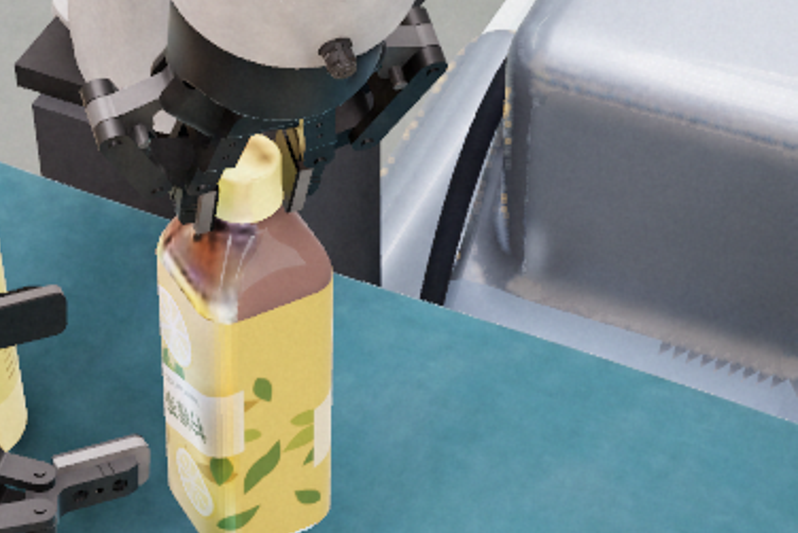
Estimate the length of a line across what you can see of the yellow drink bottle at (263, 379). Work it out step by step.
True size ~ 7.3 cm
Endpoints: (163, 385), (330, 376)
Size in the image = sqrt((330 - 163)**2 + (385 - 376)**2) = 167 px
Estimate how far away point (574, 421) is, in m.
1.212
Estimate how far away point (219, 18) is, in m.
0.829
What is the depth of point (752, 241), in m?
1.369
